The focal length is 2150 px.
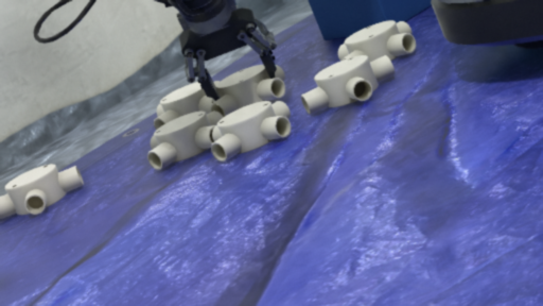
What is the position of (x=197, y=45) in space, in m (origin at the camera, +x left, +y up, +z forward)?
(0.086, 0.125, 2.503)

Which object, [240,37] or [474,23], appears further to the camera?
[240,37]

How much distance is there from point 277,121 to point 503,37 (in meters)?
0.321

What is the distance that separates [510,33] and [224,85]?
484 millimetres

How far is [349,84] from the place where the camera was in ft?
7.913

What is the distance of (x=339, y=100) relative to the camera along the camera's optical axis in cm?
242.9

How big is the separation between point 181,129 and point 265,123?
5.06 inches

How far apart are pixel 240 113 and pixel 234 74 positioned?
0.173m

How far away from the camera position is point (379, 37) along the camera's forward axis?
2.536 meters

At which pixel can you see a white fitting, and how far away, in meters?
(249, 121), 2.395 meters

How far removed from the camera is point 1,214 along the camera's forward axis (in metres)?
2.563

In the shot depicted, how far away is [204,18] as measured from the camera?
245.8 cm

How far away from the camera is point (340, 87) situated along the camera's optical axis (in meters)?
2.423

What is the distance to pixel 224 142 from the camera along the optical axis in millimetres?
2392

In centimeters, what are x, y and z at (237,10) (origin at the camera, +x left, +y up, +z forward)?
(4.0, 16.6, 250.0)

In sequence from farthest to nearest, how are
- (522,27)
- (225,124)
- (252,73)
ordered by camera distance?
(252,73), (225,124), (522,27)

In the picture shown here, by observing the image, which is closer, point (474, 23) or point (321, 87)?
point (474, 23)

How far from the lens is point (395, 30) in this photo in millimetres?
2551
